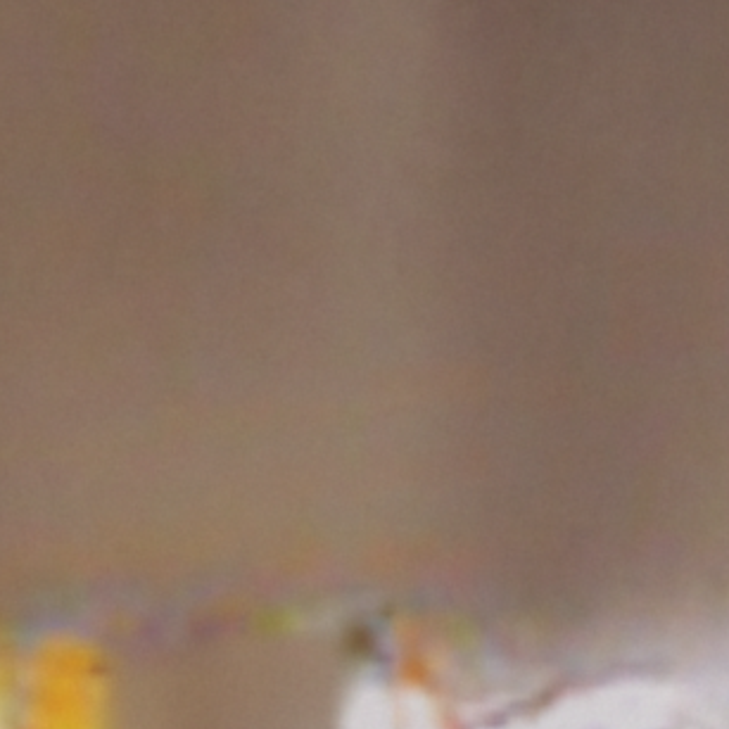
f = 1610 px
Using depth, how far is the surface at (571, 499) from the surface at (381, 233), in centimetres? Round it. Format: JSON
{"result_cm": 5}
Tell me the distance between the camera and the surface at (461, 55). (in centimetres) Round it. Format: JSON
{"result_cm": 26}
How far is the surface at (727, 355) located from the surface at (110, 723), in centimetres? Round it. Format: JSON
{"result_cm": 12}
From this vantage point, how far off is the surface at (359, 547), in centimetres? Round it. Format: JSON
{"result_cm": 27}
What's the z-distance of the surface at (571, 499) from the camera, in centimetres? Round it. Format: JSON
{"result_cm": 27}
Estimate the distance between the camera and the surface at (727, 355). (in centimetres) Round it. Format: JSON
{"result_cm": 27}
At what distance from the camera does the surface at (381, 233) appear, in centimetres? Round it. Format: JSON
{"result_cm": 26}
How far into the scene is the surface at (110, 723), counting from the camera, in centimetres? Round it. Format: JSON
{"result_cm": 26}
